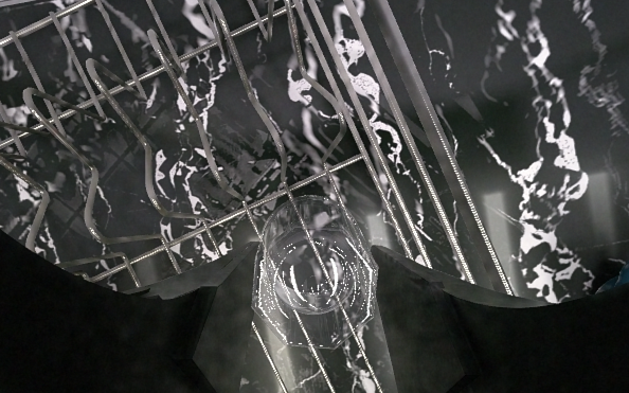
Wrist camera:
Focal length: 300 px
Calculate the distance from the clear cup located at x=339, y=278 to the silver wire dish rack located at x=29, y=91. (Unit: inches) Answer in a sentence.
The distance is about 6.1 inches.
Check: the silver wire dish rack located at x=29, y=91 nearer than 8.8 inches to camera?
Yes.
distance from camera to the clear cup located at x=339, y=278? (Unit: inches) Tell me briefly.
Roughly 4.3 inches.
